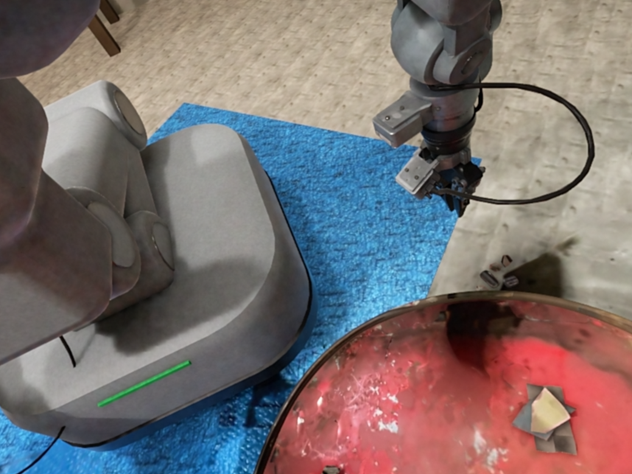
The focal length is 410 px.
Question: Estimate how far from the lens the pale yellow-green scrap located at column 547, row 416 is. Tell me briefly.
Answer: 16.7 inches.

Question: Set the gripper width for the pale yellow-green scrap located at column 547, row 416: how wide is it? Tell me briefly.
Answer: That'd be about 1.6 inches.

